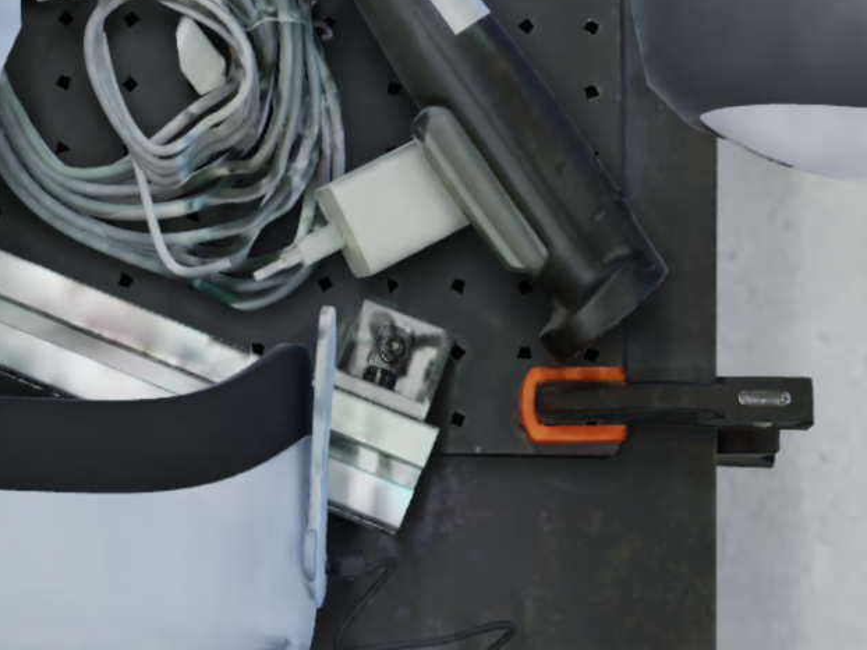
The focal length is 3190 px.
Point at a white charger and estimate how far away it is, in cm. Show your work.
Position in the image: (389, 200)
Opposite edges: (327, 184), (374, 274)
Span in pixels = sqrt((374 - 327)**2 + (274 - 184)**2) = 102 px
Actual span ~ 3.8 cm
Depth = focal length * actual span / span in pixels = 3190 * 3.8 / 102 = 118.8 cm
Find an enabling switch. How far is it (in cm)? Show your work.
Position in the image: (464, 69)
Opposite edges: (411, 133), (524, 54)
Span in pixels = sqrt((524 - 411)**2 + (133 - 54)**2) = 138 px
Actual span ~ 5.1 cm
Depth = focal length * actual span / span in pixels = 3190 * 5.1 / 138 = 117.9 cm
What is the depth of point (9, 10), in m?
1.15
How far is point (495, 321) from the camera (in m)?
1.21
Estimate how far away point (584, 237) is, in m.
1.17
